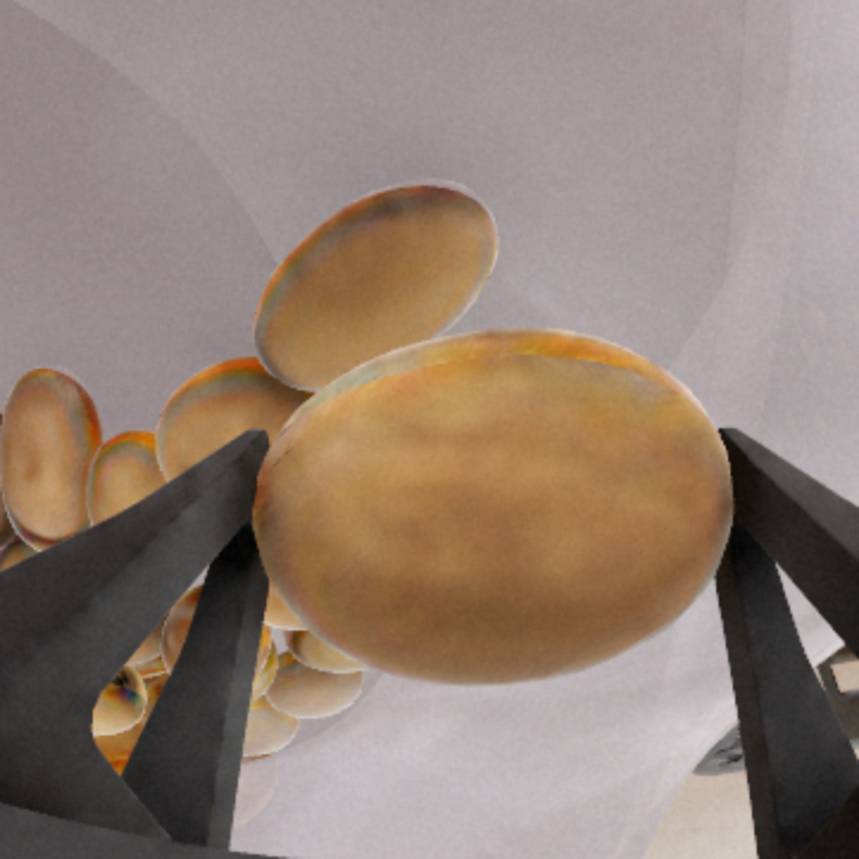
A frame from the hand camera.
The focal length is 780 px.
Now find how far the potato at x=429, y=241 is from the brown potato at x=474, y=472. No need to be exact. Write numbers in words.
eleven centimetres
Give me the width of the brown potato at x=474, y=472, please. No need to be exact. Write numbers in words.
six centimetres
